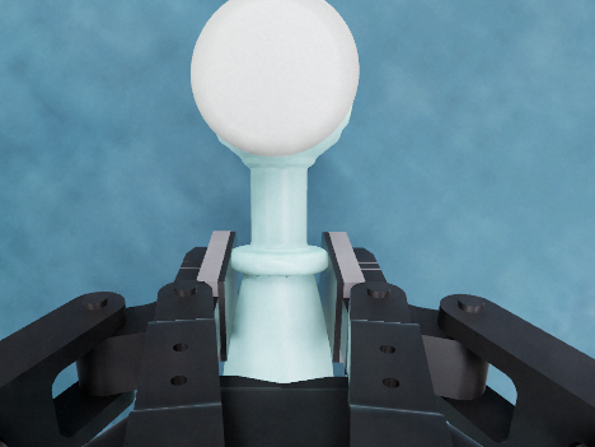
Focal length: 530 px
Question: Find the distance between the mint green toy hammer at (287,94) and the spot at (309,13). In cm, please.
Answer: 1.6 cm

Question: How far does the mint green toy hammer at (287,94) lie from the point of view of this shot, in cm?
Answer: 10.5 cm

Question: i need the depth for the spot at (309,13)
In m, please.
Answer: 0.104 m

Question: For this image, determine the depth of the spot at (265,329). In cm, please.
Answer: 13.4 cm

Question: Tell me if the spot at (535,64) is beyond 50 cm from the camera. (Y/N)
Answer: N

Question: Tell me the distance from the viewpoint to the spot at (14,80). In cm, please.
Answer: 21.6 cm

